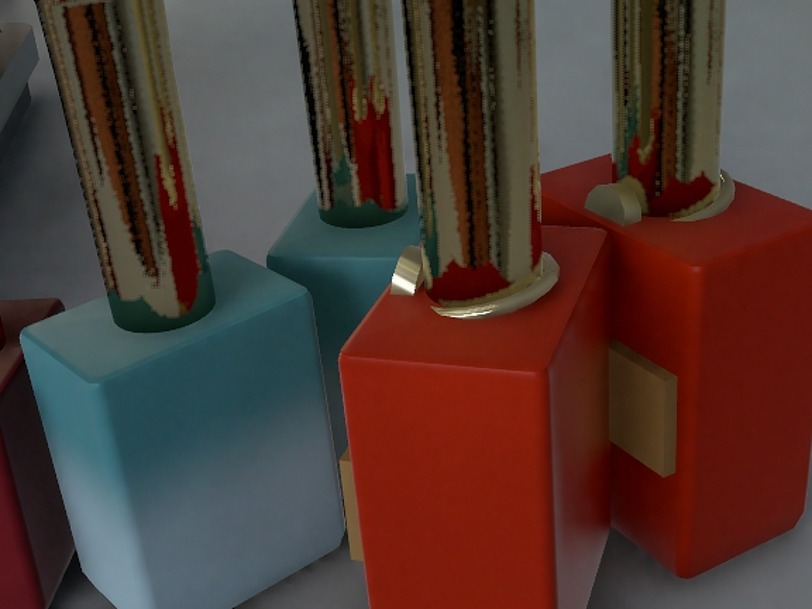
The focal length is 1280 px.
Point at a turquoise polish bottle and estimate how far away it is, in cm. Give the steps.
Location: (181, 516)
Edge pixels: (56, 475), (326, 401)
Apparent span = sqrt((326 - 56)**2 + (475 - 401)**2) = 280 px
Real span ~ 3.5 cm
Depth = focal length * real span / apparent span = 1280 * 3.5 / 280 = 16.0 cm
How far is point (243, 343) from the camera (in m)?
0.152
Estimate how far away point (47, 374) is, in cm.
15.1
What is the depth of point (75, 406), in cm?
14.8
